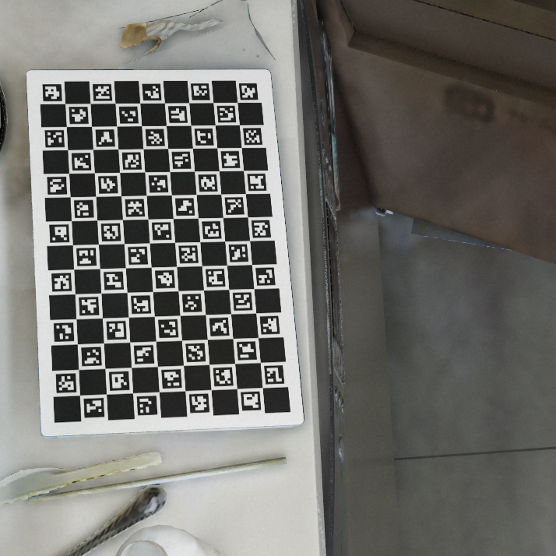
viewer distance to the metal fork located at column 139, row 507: 122 cm
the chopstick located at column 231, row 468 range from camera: 122 cm
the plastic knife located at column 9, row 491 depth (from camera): 124 cm
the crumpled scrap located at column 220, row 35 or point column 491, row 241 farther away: point column 491, row 241
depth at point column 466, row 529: 204 cm
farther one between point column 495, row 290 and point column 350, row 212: point column 495, row 290
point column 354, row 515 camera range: 146 cm
